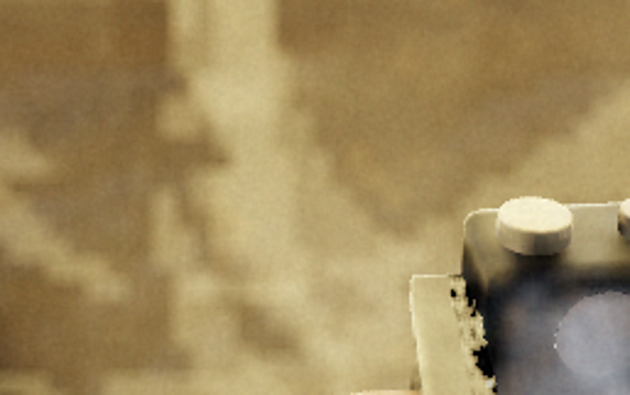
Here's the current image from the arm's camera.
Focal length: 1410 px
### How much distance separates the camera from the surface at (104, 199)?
31.9 cm

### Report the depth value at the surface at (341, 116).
31.9 cm

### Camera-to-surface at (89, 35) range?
30.2 cm

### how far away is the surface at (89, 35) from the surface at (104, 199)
3.9 cm

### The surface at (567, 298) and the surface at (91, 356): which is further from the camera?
the surface at (91, 356)

